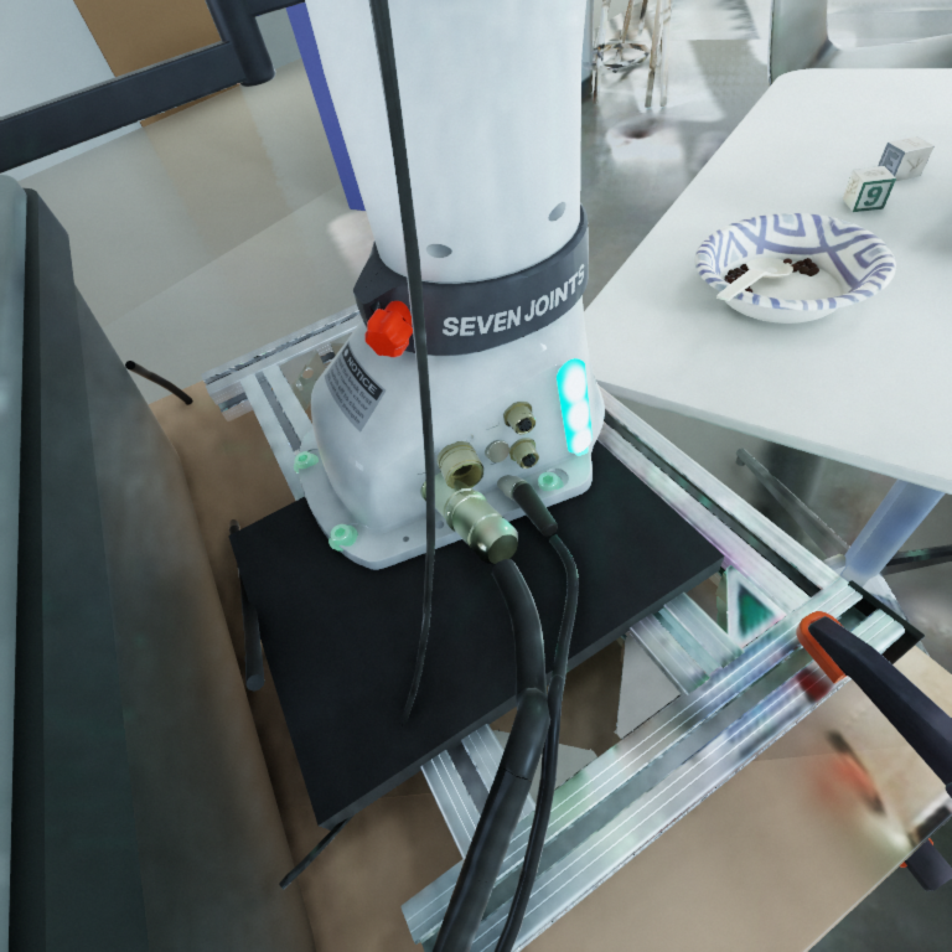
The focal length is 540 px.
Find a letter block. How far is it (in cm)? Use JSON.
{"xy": [915, 156], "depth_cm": 55.7}
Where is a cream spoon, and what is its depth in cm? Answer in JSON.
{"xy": [729, 290], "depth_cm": 42.9}
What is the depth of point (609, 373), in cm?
45.5
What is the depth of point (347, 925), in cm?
26.2
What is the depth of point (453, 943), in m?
0.191
